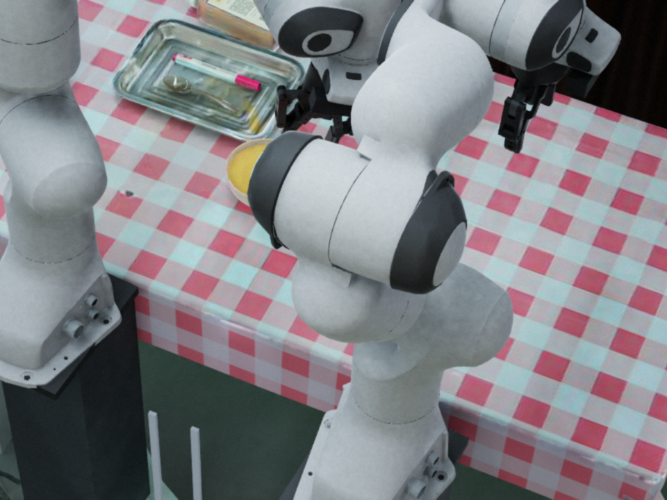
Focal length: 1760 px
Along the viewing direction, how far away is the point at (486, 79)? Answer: ~1.75 m
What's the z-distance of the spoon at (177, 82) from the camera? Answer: ~2.67 m
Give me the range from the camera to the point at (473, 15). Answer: ~1.94 m
